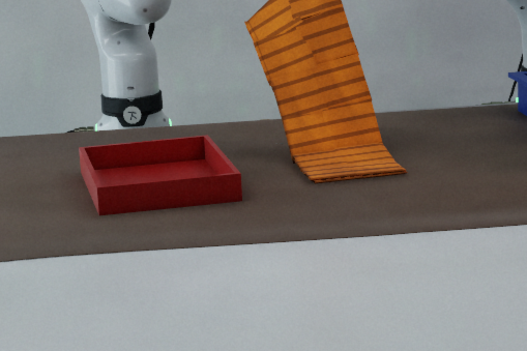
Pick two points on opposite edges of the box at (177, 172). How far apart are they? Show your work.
Physical size ≈ 23.8 cm
Opposite edges: (85, 182), (235, 166)
Size in pixels = √((235 − 85)² + (182 − 166)²) = 151 px
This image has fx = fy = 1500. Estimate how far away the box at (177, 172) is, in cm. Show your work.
Distance from the camera = focal length × physical size / size in pixels = 1500 × 23.8 / 151 = 236.4 cm
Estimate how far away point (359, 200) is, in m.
2.22
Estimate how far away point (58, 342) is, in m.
1.71
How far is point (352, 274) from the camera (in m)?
1.87
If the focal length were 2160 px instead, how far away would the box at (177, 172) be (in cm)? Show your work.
Distance from the camera = focal length × physical size / size in pixels = 2160 × 23.8 / 151 = 340.5 cm
